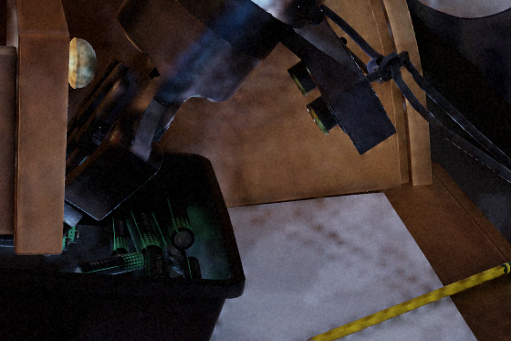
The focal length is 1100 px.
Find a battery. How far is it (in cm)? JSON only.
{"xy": [147, 233], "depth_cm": 67.4}
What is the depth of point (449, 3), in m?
0.479
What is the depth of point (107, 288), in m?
0.549
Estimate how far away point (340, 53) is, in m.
0.564
